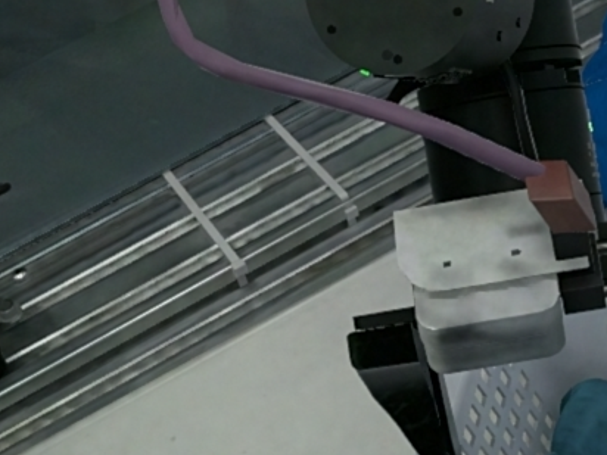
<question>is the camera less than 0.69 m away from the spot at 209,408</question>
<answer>No</answer>
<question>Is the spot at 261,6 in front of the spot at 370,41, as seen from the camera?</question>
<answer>No</answer>
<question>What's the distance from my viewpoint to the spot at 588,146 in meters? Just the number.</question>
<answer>0.687</answer>
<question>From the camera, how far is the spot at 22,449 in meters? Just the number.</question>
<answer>1.035</answer>
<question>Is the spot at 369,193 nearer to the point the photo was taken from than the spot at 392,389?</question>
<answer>No</answer>
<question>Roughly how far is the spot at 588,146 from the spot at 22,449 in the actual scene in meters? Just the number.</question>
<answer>0.443</answer>
